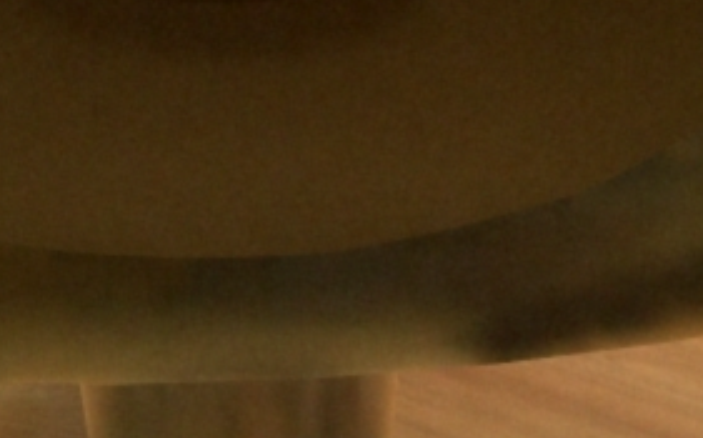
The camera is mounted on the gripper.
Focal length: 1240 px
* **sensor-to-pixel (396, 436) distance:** 11.3 in
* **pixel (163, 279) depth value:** 0.7 in
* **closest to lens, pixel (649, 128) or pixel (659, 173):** pixel (659, 173)
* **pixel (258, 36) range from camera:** 2.5 in
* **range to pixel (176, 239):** 1.7 in
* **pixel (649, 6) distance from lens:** 2.5 in
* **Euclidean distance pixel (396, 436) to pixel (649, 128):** 9.5 in
